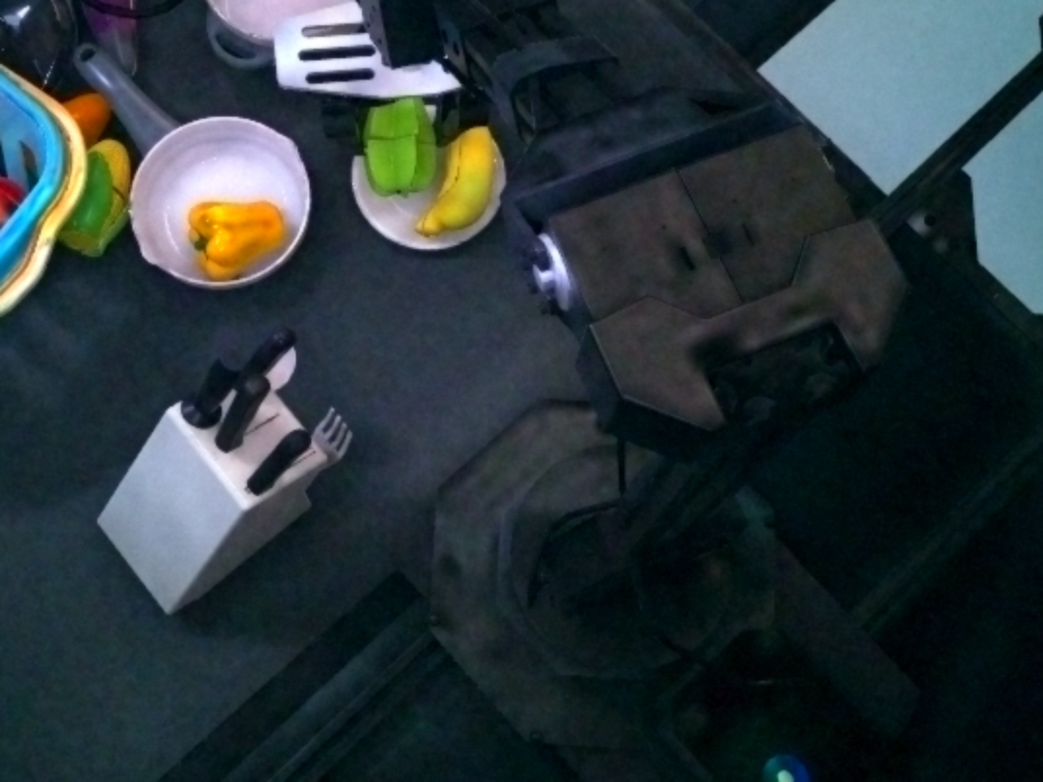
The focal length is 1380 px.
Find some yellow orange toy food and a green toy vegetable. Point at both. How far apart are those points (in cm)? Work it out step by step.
Yellow orange toy food: at (230, 238), depth ≈ 85.7 cm
Green toy vegetable: at (409, 162), depth ≈ 86.0 cm
Difference in the image plane ≈ 12.1 cm
Depth difference = 86.0 - 85.7 = 0.3 cm
Total distance = √(difference in the image plane² + depth difference²) = √(12.1² + 0.3²) = 12.1 cm
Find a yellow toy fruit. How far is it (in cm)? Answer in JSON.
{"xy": [473, 168], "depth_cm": 87.9}
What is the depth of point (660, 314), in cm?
41.3
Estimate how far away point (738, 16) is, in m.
1.100
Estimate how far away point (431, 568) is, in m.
0.827
